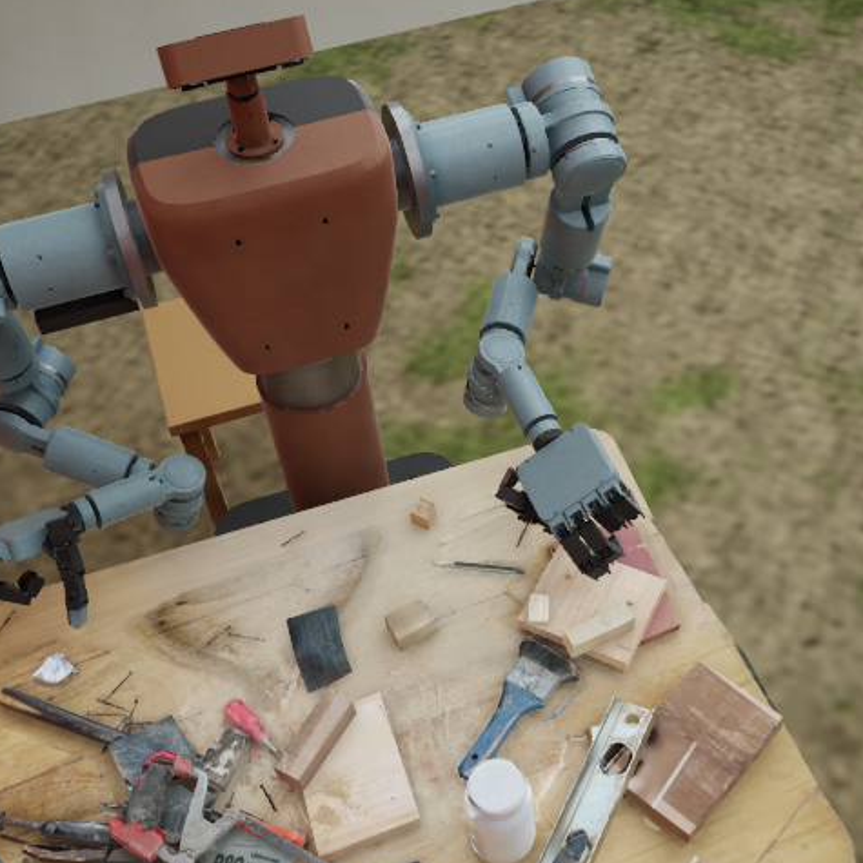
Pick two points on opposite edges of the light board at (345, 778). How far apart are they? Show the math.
Real size ≈ 12.0 cm
Opposite edges: (303, 792), (401, 761)
Apparent size = √((401 - 303)² + (792 - 761)²) = 103 px
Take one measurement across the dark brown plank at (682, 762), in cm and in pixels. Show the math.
Real size ≈ 19.3 cm
Opposite edges: (645, 810), (742, 688)
Apparent size = √((742 - 645)² + (810 - 688)²) = 156 px
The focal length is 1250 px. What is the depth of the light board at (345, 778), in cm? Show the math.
Depth = focal length · real size / apparent size = 1250 · 12.0 / 103 = 145.6 cm
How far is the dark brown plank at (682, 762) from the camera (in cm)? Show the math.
Depth = focal length · real size / apparent size = 1250 · 19.3 / 156 = 154.6 cm
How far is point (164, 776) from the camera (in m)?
1.458
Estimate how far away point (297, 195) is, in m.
1.383
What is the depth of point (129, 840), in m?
1.405
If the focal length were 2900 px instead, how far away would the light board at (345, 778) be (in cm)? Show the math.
Depth = focal length · real size / apparent size = 2900 · 12.0 / 103 = 337.9 cm
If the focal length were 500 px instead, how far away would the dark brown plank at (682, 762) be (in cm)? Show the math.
Depth = focal length · real size / apparent size = 500 · 19.3 / 156 = 61.9 cm
